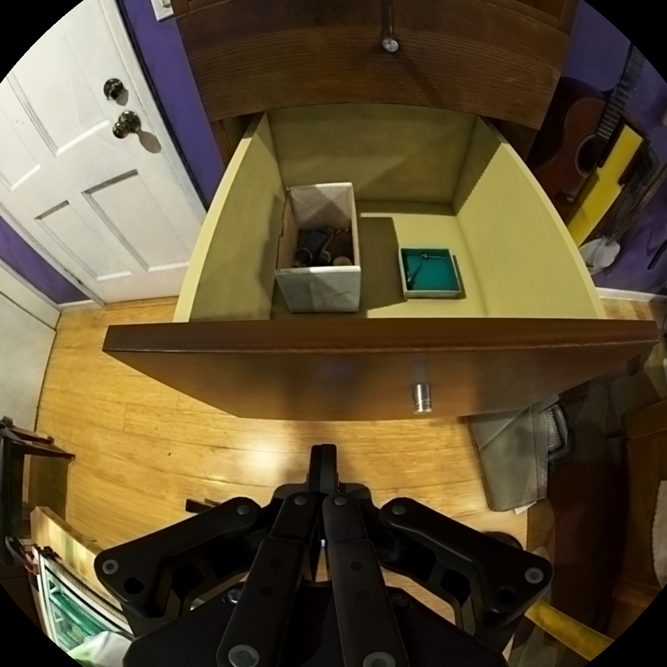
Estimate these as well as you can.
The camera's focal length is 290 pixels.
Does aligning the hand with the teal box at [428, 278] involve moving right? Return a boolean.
true

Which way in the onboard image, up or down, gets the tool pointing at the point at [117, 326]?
up

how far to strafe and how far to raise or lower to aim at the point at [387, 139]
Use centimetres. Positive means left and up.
-7.7, +28.9

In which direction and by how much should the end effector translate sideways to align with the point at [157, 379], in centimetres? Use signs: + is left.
+11.5

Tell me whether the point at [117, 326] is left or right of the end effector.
left

